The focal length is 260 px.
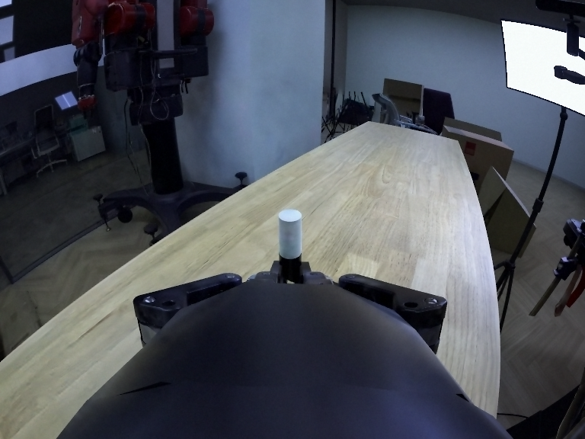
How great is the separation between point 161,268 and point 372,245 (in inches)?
12.39

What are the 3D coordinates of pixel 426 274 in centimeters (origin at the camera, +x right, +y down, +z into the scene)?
(19.0, 7.8, 32.0)

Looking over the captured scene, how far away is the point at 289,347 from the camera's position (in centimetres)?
2.5

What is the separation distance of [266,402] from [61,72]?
2058mm

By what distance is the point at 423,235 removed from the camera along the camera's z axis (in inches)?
15.73

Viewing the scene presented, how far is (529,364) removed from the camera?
0.681m

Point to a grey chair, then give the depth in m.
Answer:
(390,108), 1.745 m

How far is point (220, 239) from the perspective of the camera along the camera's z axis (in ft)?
1.279

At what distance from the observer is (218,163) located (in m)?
1.811

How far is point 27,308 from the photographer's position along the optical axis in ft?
2.809

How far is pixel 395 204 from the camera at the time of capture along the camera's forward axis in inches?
19.36

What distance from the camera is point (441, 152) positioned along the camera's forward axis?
87.2 cm

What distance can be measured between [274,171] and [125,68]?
0.957 metres

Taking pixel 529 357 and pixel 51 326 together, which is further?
pixel 529 357

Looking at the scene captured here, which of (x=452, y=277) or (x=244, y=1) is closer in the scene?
(x=452, y=277)

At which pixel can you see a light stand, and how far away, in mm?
(508, 269), 696 mm

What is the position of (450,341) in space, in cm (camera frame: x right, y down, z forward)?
(17.8, 13.7, 22.7)

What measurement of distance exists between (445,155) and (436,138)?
33.2cm

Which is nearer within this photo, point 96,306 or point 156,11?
point 96,306
